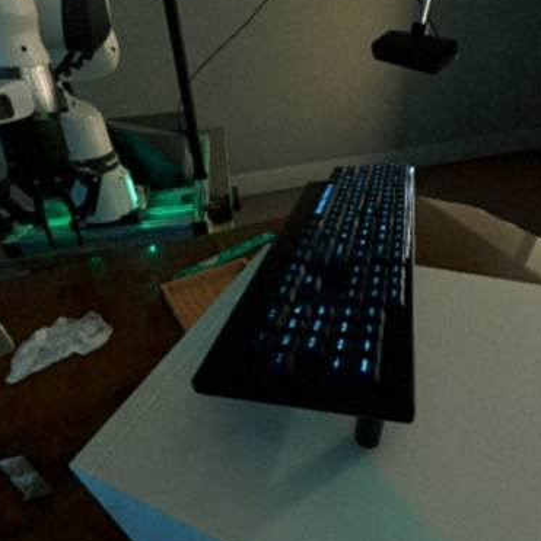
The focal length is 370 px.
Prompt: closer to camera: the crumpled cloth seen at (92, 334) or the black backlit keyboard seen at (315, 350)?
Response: The black backlit keyboard is closest.

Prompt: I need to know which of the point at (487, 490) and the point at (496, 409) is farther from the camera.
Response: I'd go with the point at (496, 409).

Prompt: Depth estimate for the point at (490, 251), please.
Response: I'd estimate 0.746 m.

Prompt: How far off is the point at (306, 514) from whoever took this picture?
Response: About 0.195 m.

